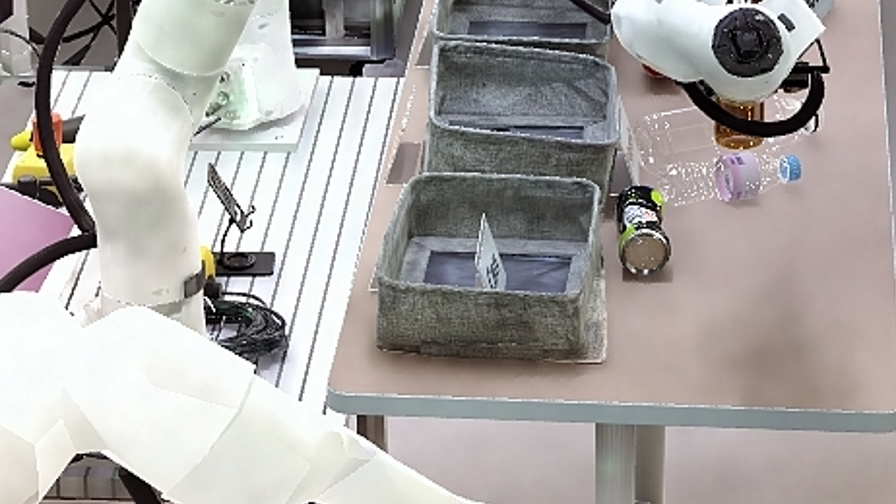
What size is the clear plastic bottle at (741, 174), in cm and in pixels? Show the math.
Real size: about 15.8 cm
Endpoints: (657, 187), (789, 168)
Size in the image = sqrt((789 - 657)^2 + (187 - 168)^2) = 133 px
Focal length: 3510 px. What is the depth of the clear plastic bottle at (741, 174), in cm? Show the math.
Distance = focal length * real size / size in the image = 3510 * 15.8 / 133 = 417.0 cm
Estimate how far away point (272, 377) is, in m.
3.991
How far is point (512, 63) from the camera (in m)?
4.268
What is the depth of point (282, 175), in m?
4.495
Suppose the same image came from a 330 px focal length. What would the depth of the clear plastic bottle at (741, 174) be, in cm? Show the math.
Distance = focal length * real size / size in the image = 330 * 15.8 / 133 = 39.2 cm
